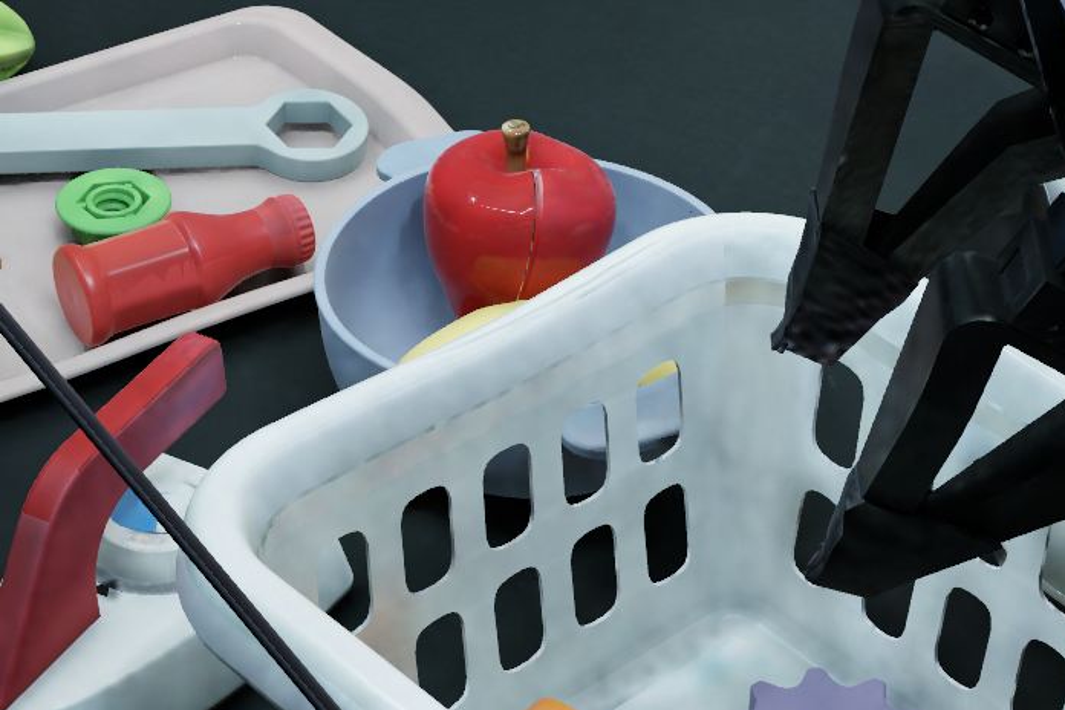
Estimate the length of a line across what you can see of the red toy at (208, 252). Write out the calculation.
Physical size ≈ 7.7 cm
Endpoints: (59, 302), (310, 218)
Size in pixels = sqrt((310 - 59)^2 + (302 - 218)^2) = 265 px
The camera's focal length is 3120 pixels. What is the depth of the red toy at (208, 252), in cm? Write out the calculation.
Distance = focal length * physical size / size in pixels = 3120 * 7.7 / 265 = 90.7 cm
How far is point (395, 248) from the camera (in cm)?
89.6
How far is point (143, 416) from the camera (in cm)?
76.9
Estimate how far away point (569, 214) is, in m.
0.851
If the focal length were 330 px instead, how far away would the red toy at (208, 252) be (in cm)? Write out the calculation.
Distance = focal length * physical size / size in pixels = 330 * 7.7 / 265 = 9.6 cm
